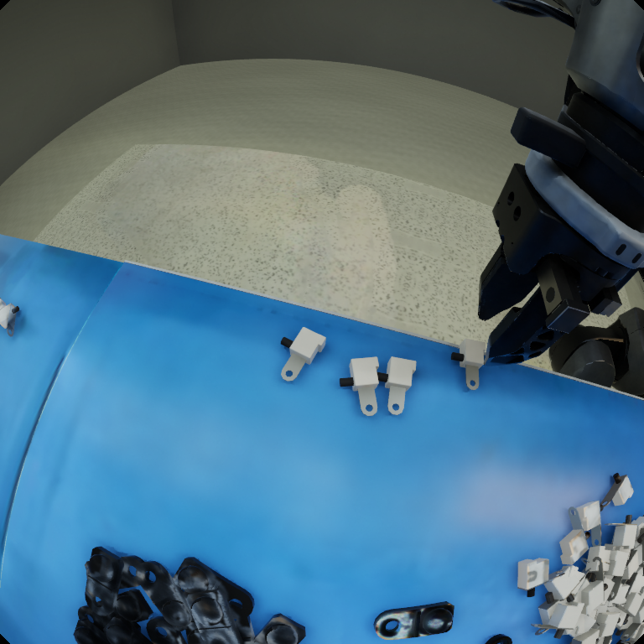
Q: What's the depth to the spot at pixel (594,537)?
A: The camera is 4.5 inches from the spot at pixel (594,537).
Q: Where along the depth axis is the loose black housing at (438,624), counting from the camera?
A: 3.7 inches.
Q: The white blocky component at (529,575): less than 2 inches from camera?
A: No
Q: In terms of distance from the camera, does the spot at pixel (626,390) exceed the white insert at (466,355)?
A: Yes
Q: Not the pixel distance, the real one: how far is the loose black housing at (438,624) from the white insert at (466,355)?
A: Around 6.4 inches.
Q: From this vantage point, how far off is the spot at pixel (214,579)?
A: 4.4 inches, roughly.
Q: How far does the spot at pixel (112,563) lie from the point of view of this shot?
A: Somewhere near 3.9 inches.
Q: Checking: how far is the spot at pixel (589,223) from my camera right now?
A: It's roughly 2.6 inches from the lens.
